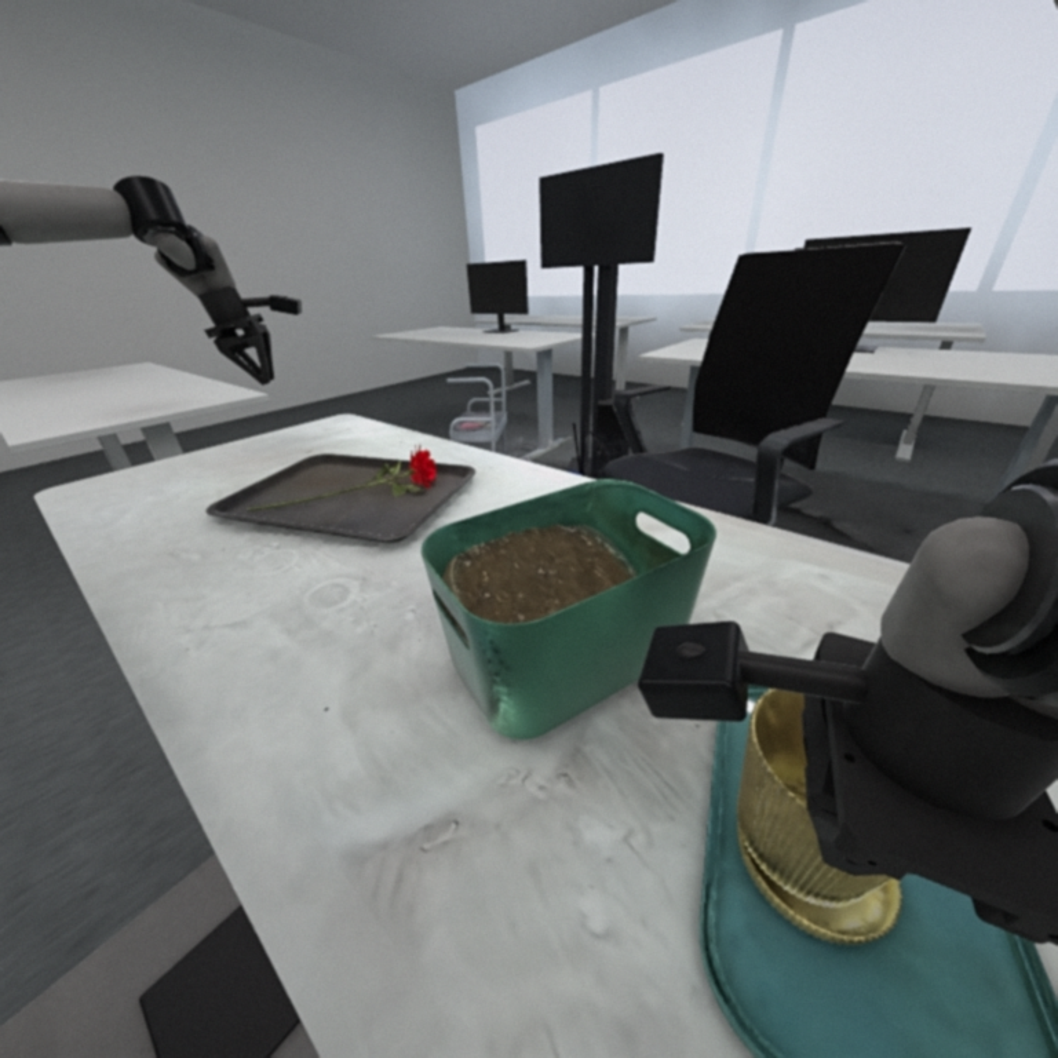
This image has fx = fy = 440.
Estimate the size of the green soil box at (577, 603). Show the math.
Real span ≈ 24.2 cm
Opposite edges: (446, 644), (708, 564)
Span in pixels = √((708 − 446)² + (644 − 564)²) = 274 px
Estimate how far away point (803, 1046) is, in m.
0.227
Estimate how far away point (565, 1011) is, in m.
0.242
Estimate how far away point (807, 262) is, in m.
1.182
